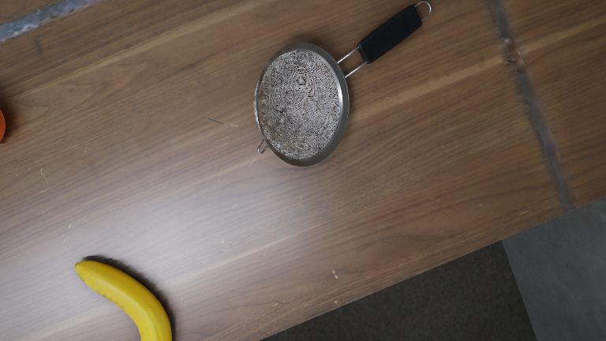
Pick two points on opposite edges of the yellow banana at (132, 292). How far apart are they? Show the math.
Physical size ≈ 3.6 cm
Opposite edges: (118, 306), (141, 284)
Size in pixels = √((141 − 118)² + (306 − 284)²) = 32 px
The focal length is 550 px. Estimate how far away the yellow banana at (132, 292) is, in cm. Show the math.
Depth = focal length × physical size / size in pixels = 550 × 3.6 / 32 = 61.9 cm
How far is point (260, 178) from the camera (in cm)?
68.9
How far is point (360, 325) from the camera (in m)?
1.613
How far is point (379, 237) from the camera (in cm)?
70.6
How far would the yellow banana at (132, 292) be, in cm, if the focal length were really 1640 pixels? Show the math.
Depth = focal length × physical size / size in pixels = 1640 × 3.6 / 32 = 184.5 cm
